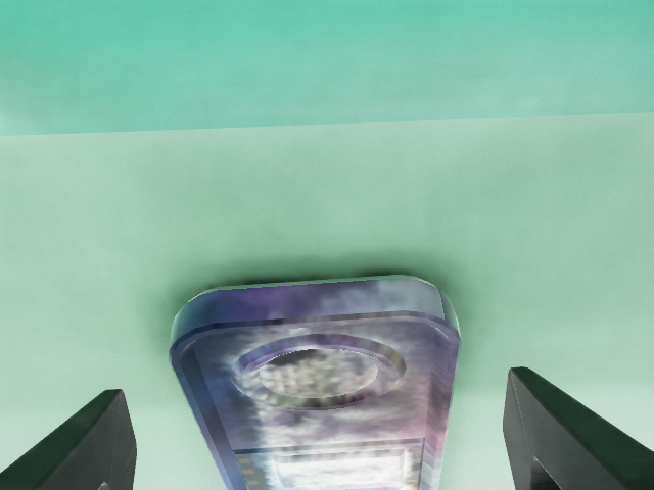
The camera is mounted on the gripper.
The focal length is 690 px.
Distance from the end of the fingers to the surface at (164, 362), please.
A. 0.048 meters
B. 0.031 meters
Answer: B.
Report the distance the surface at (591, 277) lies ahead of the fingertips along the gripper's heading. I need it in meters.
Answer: 0.006 meters
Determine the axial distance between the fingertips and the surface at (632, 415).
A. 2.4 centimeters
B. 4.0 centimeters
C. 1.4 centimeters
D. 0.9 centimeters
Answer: A.
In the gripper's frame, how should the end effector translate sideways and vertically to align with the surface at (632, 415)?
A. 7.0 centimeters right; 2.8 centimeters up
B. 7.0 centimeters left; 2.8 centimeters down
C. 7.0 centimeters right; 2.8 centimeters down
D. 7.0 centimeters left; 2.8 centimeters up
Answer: C.
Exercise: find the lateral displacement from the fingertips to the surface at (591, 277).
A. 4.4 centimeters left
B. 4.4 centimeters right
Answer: B.
